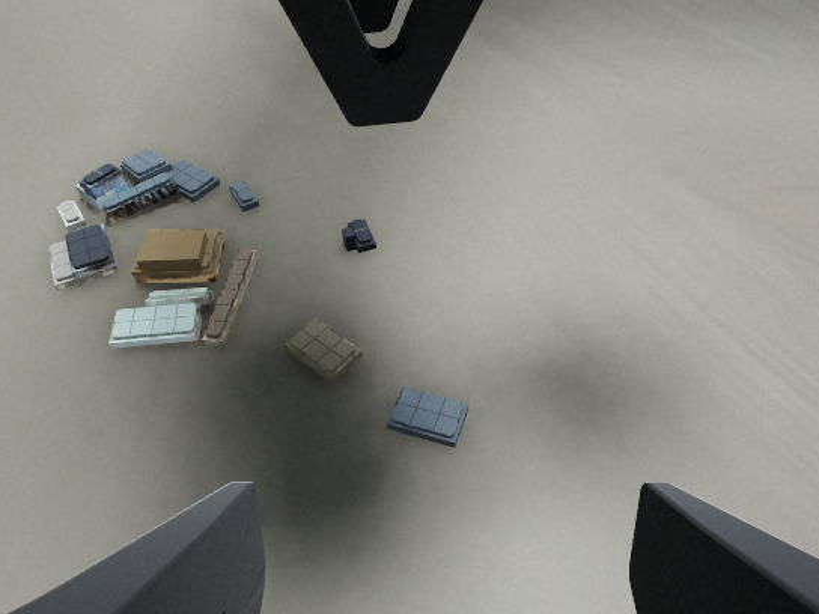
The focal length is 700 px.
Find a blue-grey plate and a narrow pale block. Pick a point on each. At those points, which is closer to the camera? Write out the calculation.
Blue-grey plate: pixel (443, 413), depth ≈ 23.1 cm
Narrow pale block: pixel (202, 292), depth ≈ 26.5 cm
Compare the depths: 23.1 < 26.5
Closer: blue-grey plate
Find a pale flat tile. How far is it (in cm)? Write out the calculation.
Location: (130, 324)
Opposite edges: (113, 329), (201, 321)
Apparent span = √((201 - 113)² + (329 - 321)²) = 88 px
Physical span ≈ 3.2 cm
Distance = focal length · physical span / apparent span = 700 · 3.2 / 88 = 25.5 cm
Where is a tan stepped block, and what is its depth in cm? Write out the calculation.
Location: (190, 246)
Opposite edges: (138, 251), (206, 249)
Apparent span = √((206 - 138)² + (251 - 249)²) = 68 px
Physical span ≈ 2.6 cm
Distance = focal length · physical span / apparent span = 700 · 2.6 / 68 = 26.8 cm
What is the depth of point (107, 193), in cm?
30.5
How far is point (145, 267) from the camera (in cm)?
27.1
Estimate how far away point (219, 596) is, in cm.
6.5
